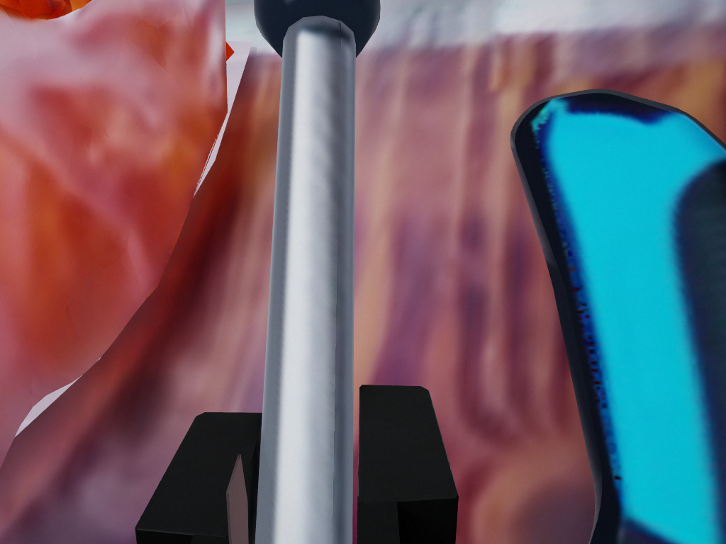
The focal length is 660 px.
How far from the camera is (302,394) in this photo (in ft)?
0.217

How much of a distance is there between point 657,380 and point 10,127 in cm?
17.0

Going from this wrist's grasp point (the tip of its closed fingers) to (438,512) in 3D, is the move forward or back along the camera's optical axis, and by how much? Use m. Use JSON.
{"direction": "back", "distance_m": 0.022}

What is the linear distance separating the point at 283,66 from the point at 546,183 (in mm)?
84

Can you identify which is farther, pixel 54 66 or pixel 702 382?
pixel 54 66

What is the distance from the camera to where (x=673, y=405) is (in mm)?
125

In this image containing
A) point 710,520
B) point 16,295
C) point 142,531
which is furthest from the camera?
point 16,295

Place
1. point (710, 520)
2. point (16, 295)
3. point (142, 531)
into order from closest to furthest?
point (142, 531) → point (710, 520) → point (16, 295)

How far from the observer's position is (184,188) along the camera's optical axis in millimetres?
193

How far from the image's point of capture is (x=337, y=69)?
0.267 ft

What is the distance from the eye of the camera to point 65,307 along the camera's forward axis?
18.7cm

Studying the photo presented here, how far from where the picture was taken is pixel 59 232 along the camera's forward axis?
0.181 metres

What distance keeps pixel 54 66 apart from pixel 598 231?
0.474ft

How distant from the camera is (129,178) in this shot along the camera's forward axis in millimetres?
185

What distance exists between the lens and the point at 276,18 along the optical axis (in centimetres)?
8.5

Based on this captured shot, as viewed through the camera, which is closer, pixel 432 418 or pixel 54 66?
pixel 432 418

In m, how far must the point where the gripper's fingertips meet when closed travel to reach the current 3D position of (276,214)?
0.027

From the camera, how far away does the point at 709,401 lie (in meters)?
0.122

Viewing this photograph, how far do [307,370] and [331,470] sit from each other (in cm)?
1.0

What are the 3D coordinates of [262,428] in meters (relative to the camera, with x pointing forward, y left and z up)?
(0.068, 0.010, -0.016)

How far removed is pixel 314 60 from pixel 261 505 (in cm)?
5.1

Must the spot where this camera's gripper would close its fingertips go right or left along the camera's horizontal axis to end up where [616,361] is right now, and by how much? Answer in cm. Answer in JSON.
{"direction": "right", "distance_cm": 5.6}

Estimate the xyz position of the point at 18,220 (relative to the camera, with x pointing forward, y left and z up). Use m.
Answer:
(0.176, 0.091, 0.014)

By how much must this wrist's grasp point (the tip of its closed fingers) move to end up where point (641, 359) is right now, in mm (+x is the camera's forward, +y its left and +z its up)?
(55, -60, 3)

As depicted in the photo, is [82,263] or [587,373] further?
[82,263]

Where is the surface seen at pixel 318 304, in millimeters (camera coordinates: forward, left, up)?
(70, 5, -3)

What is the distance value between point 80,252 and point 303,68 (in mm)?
128
